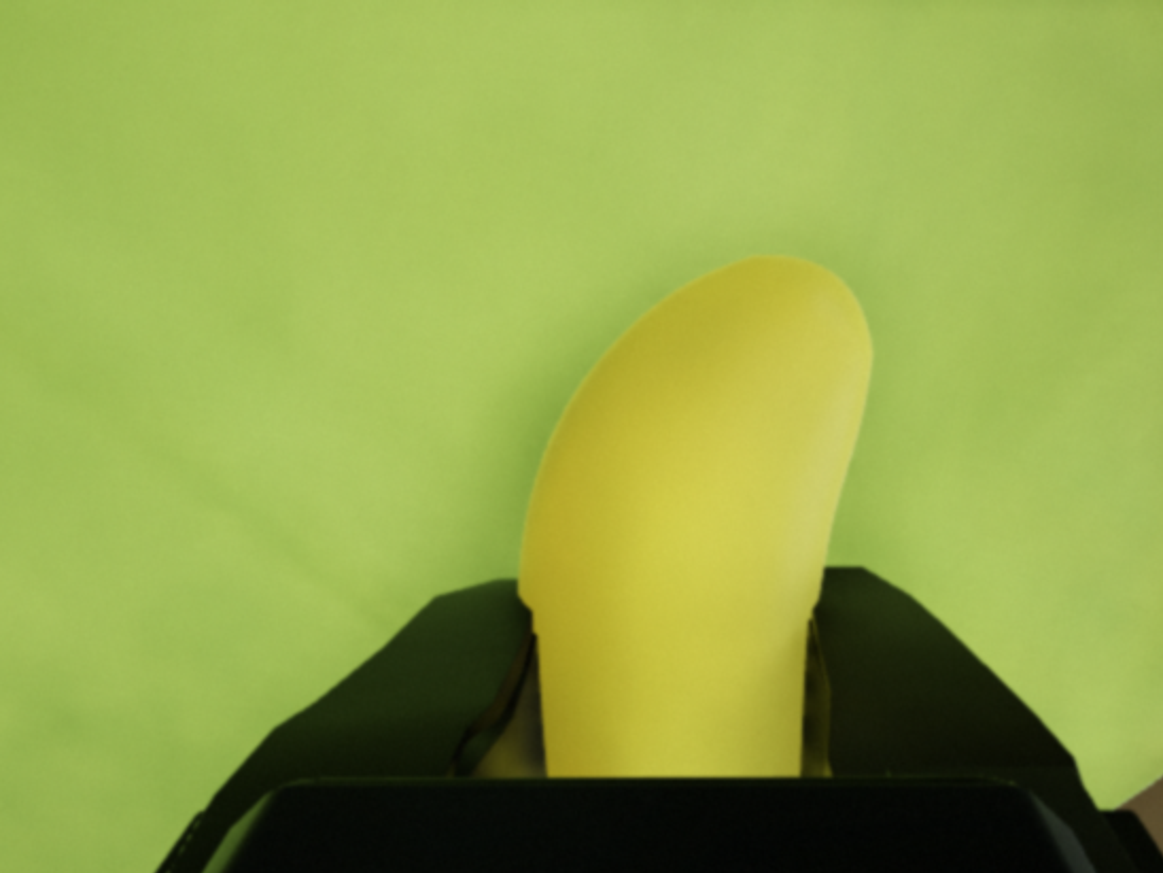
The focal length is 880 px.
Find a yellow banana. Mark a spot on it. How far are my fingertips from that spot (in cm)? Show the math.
Where the fingertips would meet: pixel (671, 651), depth ≈ 10.0 cm
Yellow banana: pixel (735, 549), depth ≈ 7.8 cm
Forward = object depth − fingertip depth = 7.8 − 10.0 = -2.2 cm
Right of the fingertips ≈ 0.6 cm
Down from the fingertips ≈ -1.4 cm
Straight-line distance = √(forward² + right² + down²) = √((-2.2)² + 0.6² + (-1.4)²) = 2.7 cm
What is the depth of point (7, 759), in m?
0.14
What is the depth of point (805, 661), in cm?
8.7
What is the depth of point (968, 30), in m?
0.11
